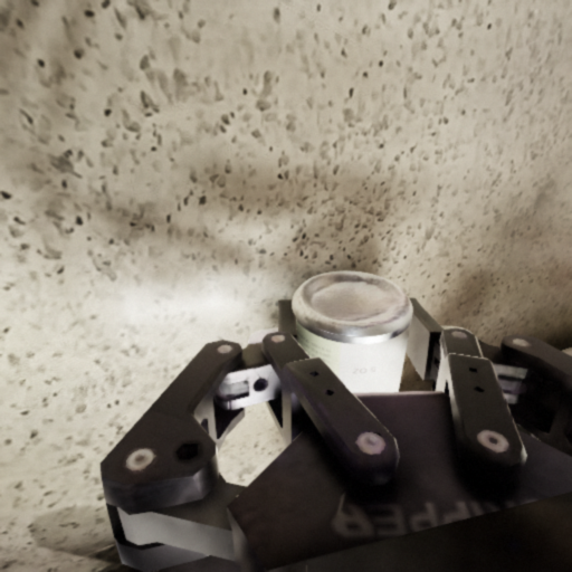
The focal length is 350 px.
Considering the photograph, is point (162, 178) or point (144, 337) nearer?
point (162, 178)

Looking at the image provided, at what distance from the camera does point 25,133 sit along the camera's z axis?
10.7 centimetres

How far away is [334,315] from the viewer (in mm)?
150

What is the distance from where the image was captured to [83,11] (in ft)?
0.33

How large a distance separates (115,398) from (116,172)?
10.1 centimetres

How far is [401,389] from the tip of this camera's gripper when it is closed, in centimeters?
11.1

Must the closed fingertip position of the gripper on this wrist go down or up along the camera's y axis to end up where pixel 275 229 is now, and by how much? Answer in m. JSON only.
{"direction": "up", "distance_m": 0.040}

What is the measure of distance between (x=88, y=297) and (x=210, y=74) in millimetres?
94

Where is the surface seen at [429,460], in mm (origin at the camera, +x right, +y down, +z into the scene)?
(31, 38, 75)

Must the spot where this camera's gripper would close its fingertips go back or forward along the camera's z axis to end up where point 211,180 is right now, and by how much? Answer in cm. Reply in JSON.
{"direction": "back", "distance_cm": 3.8}

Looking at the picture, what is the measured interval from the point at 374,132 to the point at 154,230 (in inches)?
4.06

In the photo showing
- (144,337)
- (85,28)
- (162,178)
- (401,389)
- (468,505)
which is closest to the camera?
(468,505)

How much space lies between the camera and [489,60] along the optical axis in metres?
0.16

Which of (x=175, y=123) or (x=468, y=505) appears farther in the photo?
(x=175, y=123)

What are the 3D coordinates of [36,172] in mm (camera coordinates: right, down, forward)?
(-81, -37, 112)

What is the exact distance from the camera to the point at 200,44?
0.12 m

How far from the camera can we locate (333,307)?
157mm

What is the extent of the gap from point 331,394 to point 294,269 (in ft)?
0.29

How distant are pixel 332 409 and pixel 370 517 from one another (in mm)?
23

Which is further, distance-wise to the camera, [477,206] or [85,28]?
[477,206]

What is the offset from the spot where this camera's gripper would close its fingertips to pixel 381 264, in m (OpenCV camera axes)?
(0.023, -0.026, 0.016)

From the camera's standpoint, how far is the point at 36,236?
0.394 feet

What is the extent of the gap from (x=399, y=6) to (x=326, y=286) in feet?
0.38

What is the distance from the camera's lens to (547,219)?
9.04 inches

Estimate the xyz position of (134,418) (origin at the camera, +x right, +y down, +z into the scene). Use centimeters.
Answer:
(-7.4, 6.5, 16.9)

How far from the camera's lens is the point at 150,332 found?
6.01 inches

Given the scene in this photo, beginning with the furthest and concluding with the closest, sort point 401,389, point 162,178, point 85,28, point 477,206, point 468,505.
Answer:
1. point 401,389
2. point 477,206
3. point 162,178
4. point 85,28
5. point 468,505
